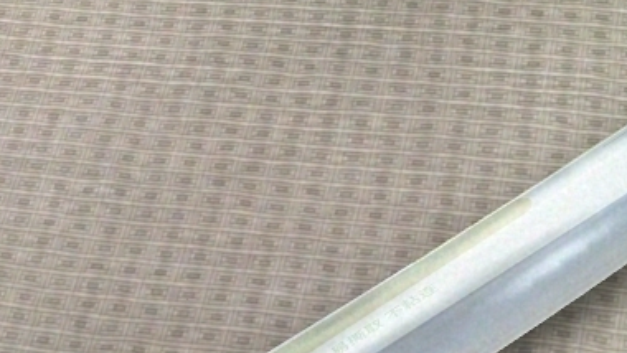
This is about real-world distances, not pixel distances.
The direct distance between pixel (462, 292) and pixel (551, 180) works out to 51 mm.
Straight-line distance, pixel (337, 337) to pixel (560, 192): 86 mm.
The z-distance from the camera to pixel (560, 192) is 702 mm.
